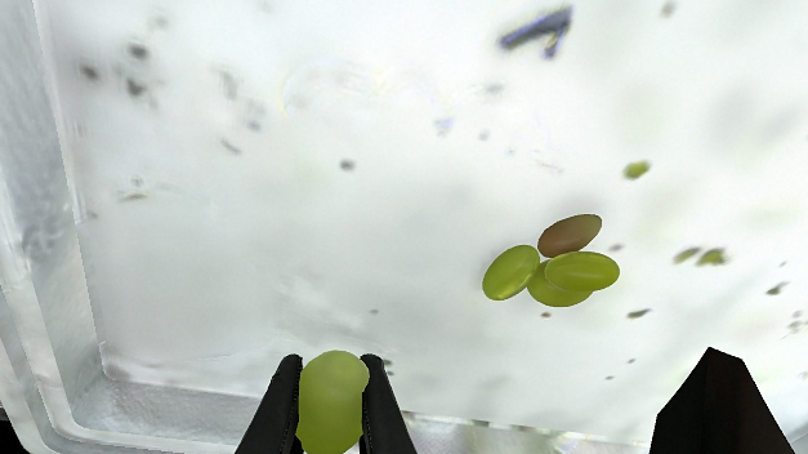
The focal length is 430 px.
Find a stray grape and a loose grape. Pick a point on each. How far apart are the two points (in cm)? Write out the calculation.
Stray grape: pixel (586, 226), depth ≈ 16.4 cm
Loose grape: pixel (601, 272), depth ≈ 15.1 cm
Offset in the image plane ≈ 1.7 cm
Depth offset = 16.4 − 15.1 = 1.3 cm
Distance = √(offset in the image plane² + depth offset²) = √(1.7² + 1.3²) = 2.1 cm
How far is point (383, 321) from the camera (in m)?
0.205
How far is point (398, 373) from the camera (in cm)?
23.1
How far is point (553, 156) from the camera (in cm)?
15.1
